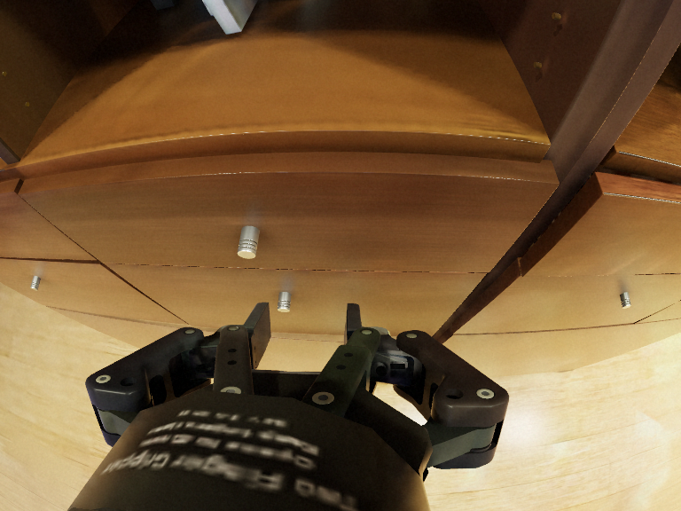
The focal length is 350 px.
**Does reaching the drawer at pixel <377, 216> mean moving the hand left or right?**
right

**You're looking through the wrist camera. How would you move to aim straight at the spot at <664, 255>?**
300 mm right; 31 mm up

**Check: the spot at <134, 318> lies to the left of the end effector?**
yes

